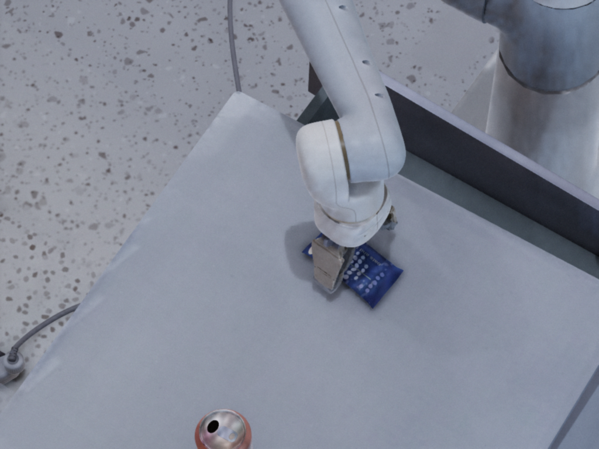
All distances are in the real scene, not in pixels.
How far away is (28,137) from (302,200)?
3.788ft

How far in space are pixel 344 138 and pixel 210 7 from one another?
153.6cm

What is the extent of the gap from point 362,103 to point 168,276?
0.42 m

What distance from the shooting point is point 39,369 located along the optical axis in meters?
2.86

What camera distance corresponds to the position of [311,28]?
2716 mm

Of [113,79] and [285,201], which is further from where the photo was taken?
[113,79]

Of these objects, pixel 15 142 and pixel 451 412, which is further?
pixel 15 142

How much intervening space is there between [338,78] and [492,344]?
1.367 ft

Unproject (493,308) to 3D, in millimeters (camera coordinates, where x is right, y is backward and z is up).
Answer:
(245, -2879, -106)

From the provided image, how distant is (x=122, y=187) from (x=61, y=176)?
0.358ft

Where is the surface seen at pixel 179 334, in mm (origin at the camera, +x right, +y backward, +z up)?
(-152, -2878, -139)

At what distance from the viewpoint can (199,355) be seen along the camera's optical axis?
2864mm

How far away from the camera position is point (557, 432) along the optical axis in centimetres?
280.0

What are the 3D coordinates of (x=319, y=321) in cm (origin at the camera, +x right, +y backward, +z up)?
(2.5, -288.0, -12.2)

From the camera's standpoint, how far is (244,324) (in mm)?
2882

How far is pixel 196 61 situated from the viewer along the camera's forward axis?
13.328ft

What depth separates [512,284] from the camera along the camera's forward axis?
2894 mm

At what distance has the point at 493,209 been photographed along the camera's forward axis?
3229mm

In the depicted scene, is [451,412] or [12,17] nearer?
[451,412]

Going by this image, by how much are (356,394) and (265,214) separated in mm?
278

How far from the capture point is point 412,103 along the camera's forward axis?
3.15 meters
